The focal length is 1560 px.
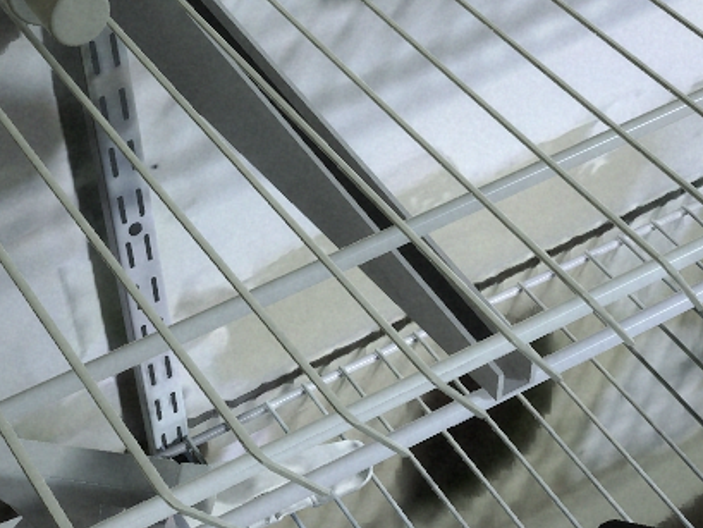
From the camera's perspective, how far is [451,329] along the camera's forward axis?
17.60 inches

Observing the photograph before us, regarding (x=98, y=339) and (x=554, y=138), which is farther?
(x=554, y=138)

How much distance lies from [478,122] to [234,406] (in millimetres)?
224

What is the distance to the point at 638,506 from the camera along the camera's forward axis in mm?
1349

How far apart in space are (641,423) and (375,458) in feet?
2.795

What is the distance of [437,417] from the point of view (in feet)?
1.432

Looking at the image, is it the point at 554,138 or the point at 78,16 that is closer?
the point at 78,16

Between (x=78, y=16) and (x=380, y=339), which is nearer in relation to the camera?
(x=78, y=16)

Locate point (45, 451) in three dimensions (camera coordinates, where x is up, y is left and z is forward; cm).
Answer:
(-6.5, 10.6, 53.3)

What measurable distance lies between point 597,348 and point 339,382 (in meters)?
0.536

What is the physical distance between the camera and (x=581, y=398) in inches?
45.95

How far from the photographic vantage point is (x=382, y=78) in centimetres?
82.2

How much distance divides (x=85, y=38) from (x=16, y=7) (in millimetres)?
26

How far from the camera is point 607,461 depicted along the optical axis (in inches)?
49.61

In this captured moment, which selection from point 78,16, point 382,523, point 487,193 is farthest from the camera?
point 382,523

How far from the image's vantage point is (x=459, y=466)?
3.728 feet

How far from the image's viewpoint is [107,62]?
68.8 cm

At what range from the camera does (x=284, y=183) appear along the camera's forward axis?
1.709 feet

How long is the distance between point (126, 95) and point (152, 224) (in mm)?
85

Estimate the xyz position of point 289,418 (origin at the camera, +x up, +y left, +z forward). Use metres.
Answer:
(-0.097, 0.039, 0.979)

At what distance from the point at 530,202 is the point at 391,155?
13.5cm

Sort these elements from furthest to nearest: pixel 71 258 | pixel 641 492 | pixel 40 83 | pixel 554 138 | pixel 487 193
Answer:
pixel 641 492 → pixel 554 138 → pixel 71 258 → pixel 40 83 → pixel 487 193

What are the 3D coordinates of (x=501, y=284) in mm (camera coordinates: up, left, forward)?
(-13, -96, 1008)
